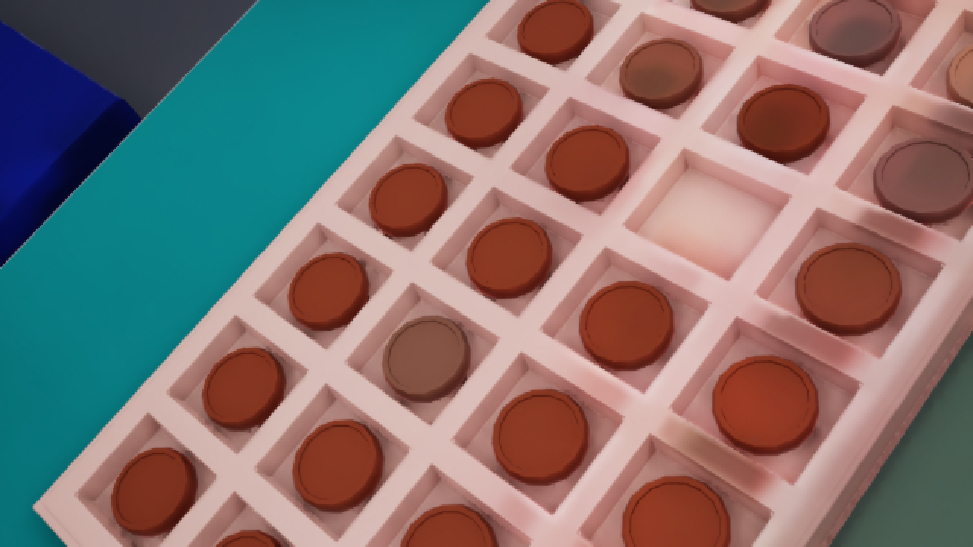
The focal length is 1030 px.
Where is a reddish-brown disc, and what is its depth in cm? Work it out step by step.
Location: (748, 391)
Opposite edges: (711, 404), (819, 404)
Apparent size = 819 - 711 = 108 px
Real size ≈ 4.5 cm
Depth = focal length · real size / apparent size = 1030 · 4.5 / 108 = 42.9 cm
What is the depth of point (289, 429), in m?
0.506
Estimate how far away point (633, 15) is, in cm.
57.6
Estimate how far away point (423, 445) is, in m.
0.478
